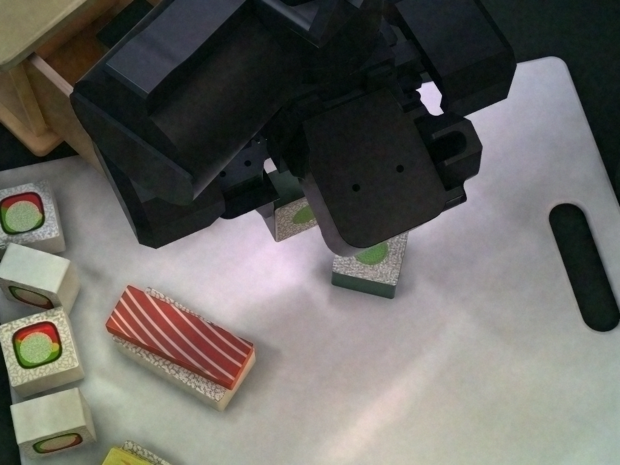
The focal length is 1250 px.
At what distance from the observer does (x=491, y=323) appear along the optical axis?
2.301 ft

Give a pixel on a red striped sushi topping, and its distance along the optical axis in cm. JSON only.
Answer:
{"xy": [152, 330], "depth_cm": 66.3}

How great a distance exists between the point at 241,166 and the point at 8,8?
0.655 ft

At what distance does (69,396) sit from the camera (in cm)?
64.4

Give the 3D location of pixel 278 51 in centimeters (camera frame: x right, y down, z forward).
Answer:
(-1.1, -6.2, 43.0)

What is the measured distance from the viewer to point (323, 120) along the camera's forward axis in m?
0.502

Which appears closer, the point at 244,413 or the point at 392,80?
the point at 392,80

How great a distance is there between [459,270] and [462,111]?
168mm

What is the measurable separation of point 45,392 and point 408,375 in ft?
0.654

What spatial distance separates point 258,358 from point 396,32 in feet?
0.761

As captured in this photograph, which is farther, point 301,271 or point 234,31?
point 301,271

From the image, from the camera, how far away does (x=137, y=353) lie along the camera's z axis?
0.670m

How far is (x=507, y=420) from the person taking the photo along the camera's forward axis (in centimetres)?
67.9

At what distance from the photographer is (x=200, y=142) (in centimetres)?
41.6

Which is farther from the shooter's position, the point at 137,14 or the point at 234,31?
the point at 137,14

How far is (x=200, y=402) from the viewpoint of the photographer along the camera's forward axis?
0.682 metres

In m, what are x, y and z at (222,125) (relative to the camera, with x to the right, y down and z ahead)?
(-0.029, -0.036, 0.421)

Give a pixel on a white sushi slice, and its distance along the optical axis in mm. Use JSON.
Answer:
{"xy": [32, 268], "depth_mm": 671}

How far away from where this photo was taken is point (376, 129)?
50.6cm
